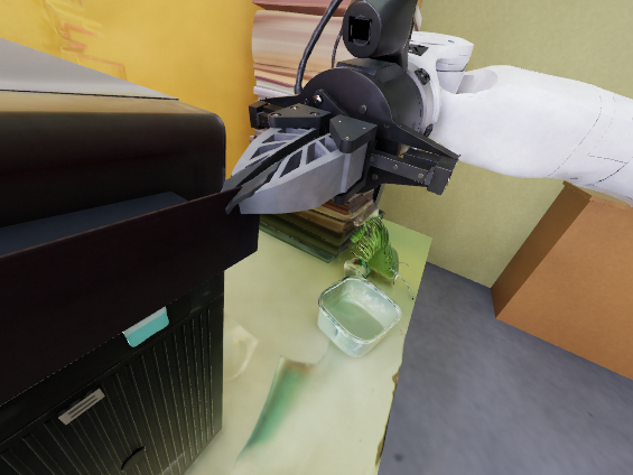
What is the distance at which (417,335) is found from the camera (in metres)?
1.519

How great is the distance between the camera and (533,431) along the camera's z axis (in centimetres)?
114.4

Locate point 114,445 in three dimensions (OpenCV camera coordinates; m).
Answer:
(-0.138, 0.143, 0.176)

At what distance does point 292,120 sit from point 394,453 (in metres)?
1.289

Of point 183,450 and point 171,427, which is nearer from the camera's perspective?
point 171,427

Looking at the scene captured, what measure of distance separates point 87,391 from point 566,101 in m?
0.388

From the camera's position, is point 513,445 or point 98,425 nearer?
point 98,425

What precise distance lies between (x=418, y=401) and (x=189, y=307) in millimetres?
1359

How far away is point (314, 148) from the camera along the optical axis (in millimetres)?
137

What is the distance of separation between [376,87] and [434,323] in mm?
1801

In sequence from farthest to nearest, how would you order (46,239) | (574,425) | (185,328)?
(574,425) → (185,328) → (46,239)

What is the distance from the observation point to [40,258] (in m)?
0.061

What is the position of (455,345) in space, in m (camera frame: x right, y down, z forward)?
(0.861, 0.666, 1.506)

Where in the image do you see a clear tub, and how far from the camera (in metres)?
[347, 300], 0.579 metres

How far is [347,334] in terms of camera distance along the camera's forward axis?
1.371 feet

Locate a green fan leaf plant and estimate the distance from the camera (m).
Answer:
(379,260), 0.630 m

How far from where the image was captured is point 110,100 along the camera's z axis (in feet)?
0.410

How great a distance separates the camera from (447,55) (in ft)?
0.687

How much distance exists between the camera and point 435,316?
169.4 centimetres
